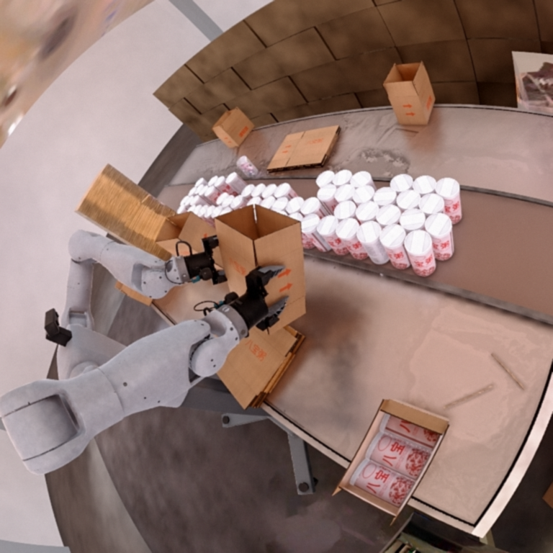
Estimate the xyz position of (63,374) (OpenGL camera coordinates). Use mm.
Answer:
(-532, -245, -508)

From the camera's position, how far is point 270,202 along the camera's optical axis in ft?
3.142

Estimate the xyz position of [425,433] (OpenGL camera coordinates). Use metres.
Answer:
(0.273, -0.288, -0.393)

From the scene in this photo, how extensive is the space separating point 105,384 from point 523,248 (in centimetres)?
89.7

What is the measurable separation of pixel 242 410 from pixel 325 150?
1165 mm

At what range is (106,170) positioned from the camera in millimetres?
1071

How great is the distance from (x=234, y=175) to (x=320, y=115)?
0.606m

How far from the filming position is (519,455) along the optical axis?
1.082ft

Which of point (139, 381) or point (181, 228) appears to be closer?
point (139, 381)

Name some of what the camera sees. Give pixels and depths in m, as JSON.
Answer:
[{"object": "can", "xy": [371, 243], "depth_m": 0.652}, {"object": "brown box", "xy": [397, 406], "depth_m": 0.429}]

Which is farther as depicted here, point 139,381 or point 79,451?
point 139,381

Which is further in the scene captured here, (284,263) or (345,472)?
(284,263)

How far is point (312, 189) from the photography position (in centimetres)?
104.5

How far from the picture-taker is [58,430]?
0.221 m

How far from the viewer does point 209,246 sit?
2.381 ft

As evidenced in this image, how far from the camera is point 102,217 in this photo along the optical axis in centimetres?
111.9

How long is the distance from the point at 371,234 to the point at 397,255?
0.275ft

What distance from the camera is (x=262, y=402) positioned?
77.4cm
